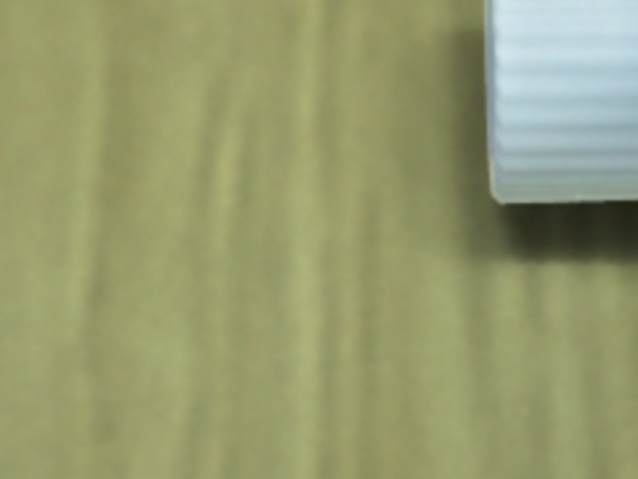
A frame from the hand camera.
Q: How far is the spot at pixel [113, 102] from me, looking through this camera, in centimeters? Roughly is fine.
A: 22 cm.
Q: distance from camera to the spot at pixel [519, 84], in centimeters? Roughly is fine.
A: 18 cm.
Q: How far into the scene is the spot at pixel [615, 269], counting from the camera, in centimeters? Roughly is fine.
A: 21 cm.
Q: I'd like the distance from the camera to the spot at pixel [503, 274]. Measure in centimeters. Roughly is fine.
A: 21 cm.
Q: Give me the direct distance from the spot at pixel [113, 102] to the spot at pixel [404, 368]. Measure in centimeters. Roughly is fine.
A: 5 cm.
Q: For this image, determine the depth of the spot at pixel [636, 469]. Measure in centimeters. Roughly is fine.
A: 20 cm.
Q: Estimate the distance from the camera to the spot at pixel [105, 376]. Measure in centimeters. Roughly is fine.
A: 20 cm.
Q: Could you estimate how far the spot at pixel [404, 368] is from the camera, in centimeters? Roughly is fine.
A: 20 cm.
